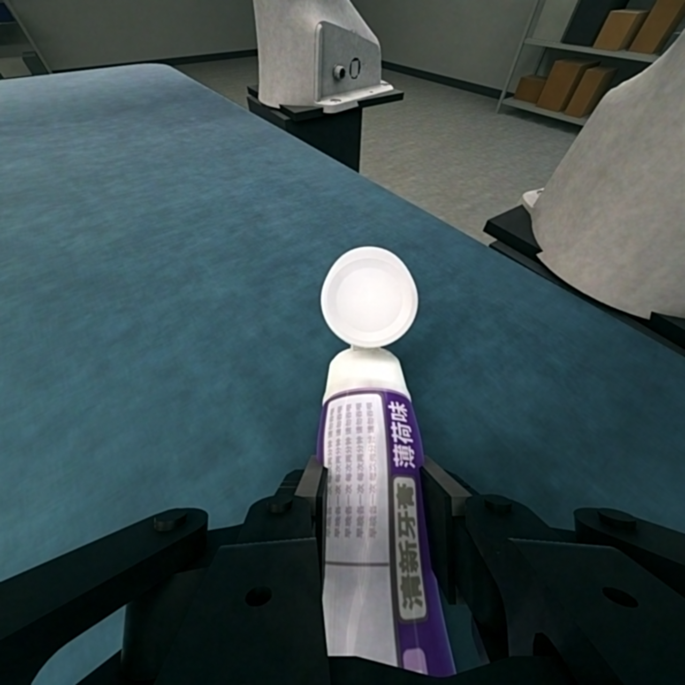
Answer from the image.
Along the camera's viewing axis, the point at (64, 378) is 14.6 centimeters out.
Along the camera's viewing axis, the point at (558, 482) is 11.8 centimeters out.
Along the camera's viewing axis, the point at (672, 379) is 14.8 centimeters out.
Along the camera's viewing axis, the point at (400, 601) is 6.3 centimeters out.
